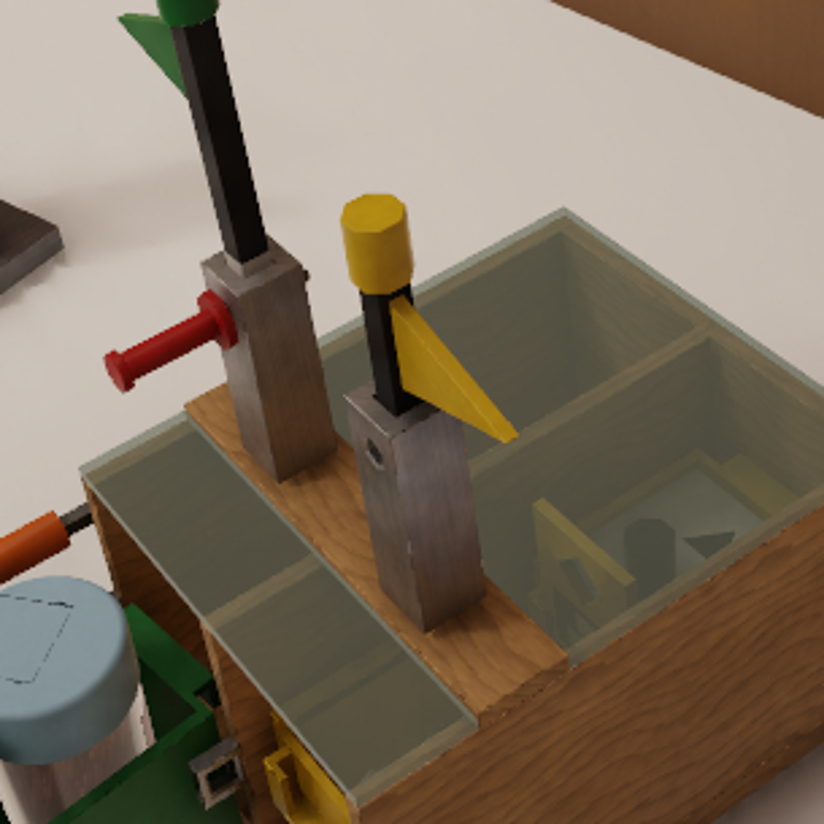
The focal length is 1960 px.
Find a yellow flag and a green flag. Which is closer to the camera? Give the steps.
Yellow flag: pixel (384, 249), depth ~ 42.9 cm
Green flag: pixel (187, 63), depth ~ 47.9 cm
Comparison: 42.9 < 47.9
Closer: yellow flag
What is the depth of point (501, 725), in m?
0.478
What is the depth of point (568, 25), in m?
0.913
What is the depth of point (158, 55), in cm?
50.3
